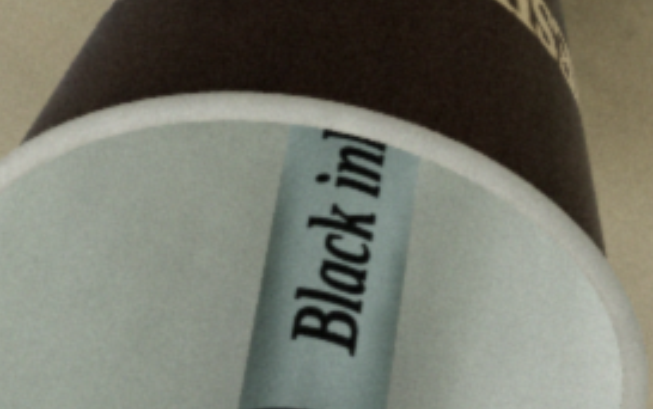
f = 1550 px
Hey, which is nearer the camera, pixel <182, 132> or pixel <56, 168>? pixel <56, 168>
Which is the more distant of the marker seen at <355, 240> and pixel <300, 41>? the marker seen at <355, 240>
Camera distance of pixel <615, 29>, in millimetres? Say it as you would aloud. two hundred seventy-eight millimetres
